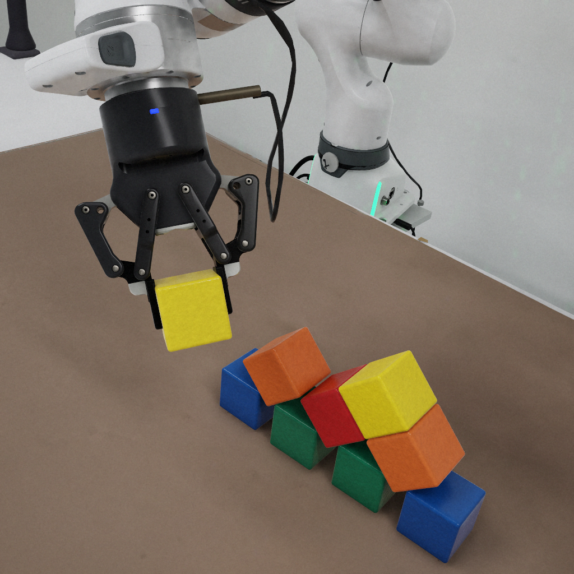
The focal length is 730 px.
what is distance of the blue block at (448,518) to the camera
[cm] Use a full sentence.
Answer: In this image, the depth of the blue block at (448,518) is roughly 56.5 cm.
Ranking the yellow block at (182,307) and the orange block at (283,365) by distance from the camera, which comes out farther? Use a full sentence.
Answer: As for the yellow block at (182,307) and the orange block at (283,365), the farther away is the orange block.
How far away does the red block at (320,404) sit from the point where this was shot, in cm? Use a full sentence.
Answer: As far as I can tell, the red block at (320,404) is 61.1 cm from the camera.
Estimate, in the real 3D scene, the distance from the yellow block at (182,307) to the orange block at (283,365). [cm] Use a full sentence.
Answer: As the crow flies, the yellow block at (182,307) to the orange block at (283,365) is 13.2 cm.
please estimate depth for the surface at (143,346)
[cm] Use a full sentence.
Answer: From where the picture was taken, the surface at (143,346) is about 77.9 cm away.
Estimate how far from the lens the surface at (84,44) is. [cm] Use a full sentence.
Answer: From the viewpoint of this photo, the surface at (84,44) is 46.0 cm away.
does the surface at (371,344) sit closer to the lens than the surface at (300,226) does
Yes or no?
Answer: Yes
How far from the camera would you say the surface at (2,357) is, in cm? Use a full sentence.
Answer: Seen from the camera, the surface at (2,357) lies at a depth of 74.2 cm.
